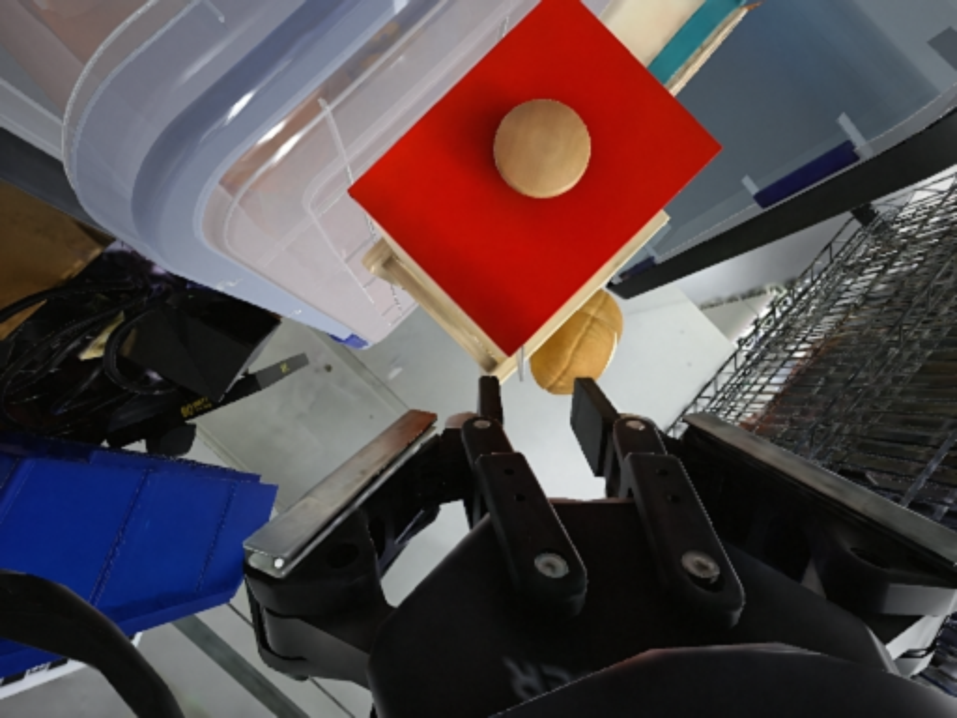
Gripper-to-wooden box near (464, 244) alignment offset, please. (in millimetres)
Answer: The alignment correction needed for the wooden box near (464, 244) in the tool frame is 28 millimeters left and 60 millimeters up.
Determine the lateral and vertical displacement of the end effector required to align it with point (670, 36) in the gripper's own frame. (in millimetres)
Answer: Along its own axes, the gripper should go toward point (670, 36) by 84 millimeters right and 160 millimeters up.
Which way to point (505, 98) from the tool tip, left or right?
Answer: In this image, point (505, 98) sits on the gripper's left.
